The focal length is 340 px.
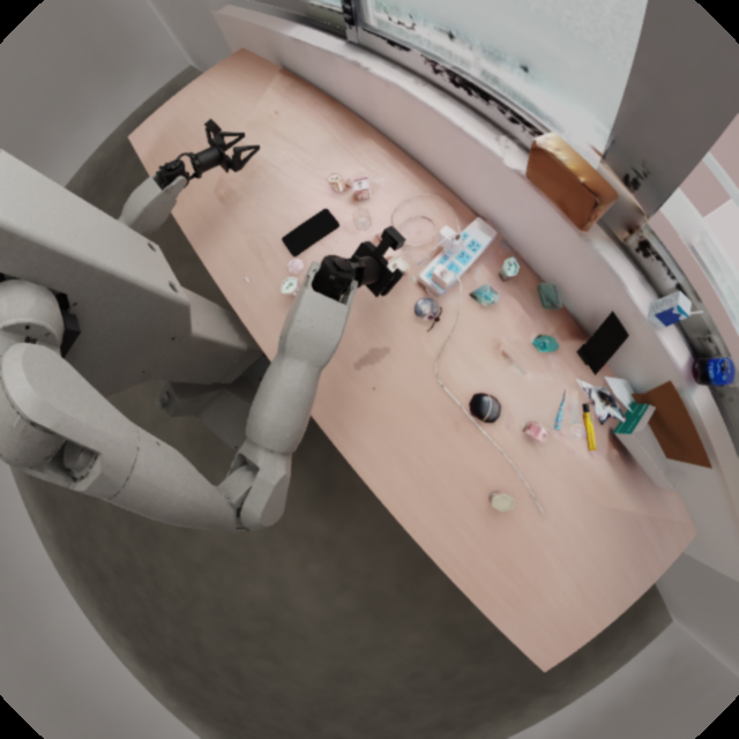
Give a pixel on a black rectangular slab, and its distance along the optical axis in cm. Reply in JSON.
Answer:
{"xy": [605, 337], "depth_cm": 62.9}

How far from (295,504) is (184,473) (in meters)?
1.242

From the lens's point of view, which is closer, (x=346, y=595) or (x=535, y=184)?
(x=535, y=184)

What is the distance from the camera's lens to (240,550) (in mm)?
1545

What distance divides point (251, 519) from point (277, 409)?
20.2 cm

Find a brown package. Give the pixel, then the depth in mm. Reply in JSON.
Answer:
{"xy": [567, 183], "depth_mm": 504}

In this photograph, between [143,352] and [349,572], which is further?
[349,572]

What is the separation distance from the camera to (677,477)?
2.009 ft

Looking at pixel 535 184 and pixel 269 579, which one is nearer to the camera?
pixel 535 184

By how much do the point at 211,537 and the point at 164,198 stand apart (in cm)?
167.0

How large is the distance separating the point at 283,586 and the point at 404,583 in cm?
63.9

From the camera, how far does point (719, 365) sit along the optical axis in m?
0.397

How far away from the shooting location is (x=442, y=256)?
765 millimetres

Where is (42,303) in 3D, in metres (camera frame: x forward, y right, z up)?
(0.259, -0.382, 0.077)

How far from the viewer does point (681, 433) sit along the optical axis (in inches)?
21.17

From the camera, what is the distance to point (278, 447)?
0.544 m

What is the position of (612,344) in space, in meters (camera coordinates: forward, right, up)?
(0.621, 0.542, 0.055)

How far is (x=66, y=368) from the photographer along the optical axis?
28.0 centimetres

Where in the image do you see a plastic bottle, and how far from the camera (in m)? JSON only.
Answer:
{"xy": [702, 370], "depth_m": 0.446}

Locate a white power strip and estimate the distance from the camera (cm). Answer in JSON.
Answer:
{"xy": [477, 236], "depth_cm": 75.9}

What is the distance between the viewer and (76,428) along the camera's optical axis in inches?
10.04
